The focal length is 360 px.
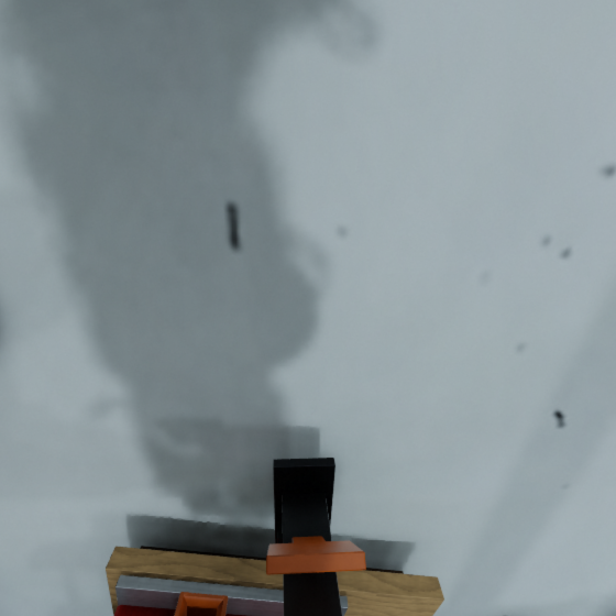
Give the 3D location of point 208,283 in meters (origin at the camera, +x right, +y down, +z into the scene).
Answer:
(-0.033, -0.007, 0.121)

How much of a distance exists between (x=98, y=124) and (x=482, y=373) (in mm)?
148

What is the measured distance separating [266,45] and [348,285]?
0.220 feet

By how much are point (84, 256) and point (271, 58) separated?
0.261ft

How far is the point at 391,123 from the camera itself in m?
0.104

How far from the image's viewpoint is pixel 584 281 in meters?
0.123

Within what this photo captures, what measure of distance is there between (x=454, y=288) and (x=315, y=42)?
8.0 centimetres

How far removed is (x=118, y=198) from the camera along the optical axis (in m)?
0.109

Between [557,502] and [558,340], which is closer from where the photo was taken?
[558,340]

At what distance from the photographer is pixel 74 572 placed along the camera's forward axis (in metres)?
0.189

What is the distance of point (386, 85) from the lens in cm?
10.0

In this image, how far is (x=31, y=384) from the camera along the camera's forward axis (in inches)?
5.34

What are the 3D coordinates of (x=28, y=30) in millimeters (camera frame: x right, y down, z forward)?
(-68, -66, 94)

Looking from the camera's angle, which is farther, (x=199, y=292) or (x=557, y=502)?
(x=557, y=502)

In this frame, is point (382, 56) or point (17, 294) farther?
point (17, 294)

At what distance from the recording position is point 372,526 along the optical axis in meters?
0.176

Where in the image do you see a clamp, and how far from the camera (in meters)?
(317, 562), 0.081 meters

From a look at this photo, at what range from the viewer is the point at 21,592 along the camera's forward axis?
0.197m
